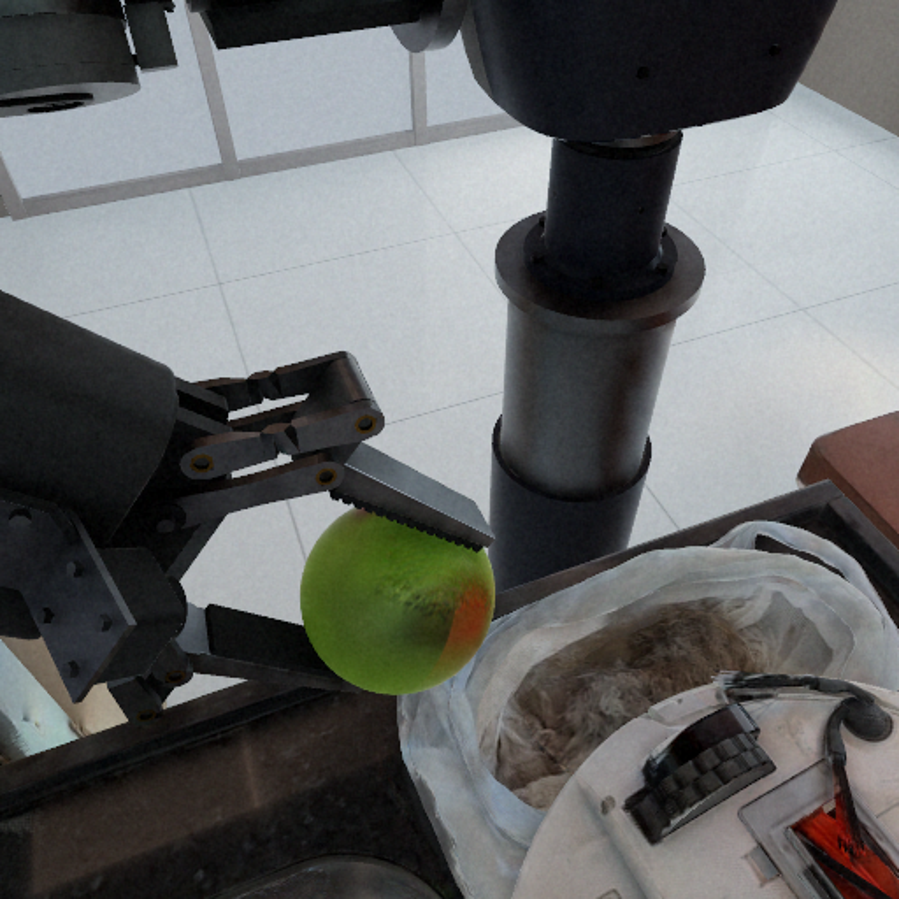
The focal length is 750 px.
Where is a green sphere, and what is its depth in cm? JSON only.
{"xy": [362, 578], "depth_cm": 23.9}
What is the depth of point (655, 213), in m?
0.60
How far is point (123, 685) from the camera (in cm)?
23.0
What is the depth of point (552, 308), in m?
0.62
